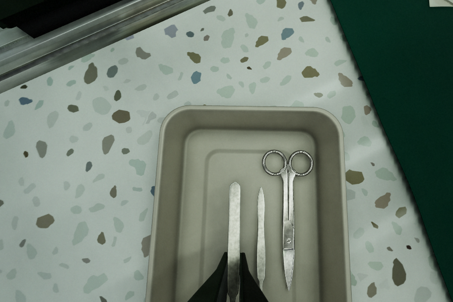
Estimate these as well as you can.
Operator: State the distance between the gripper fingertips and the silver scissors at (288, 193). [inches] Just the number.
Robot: 3.3
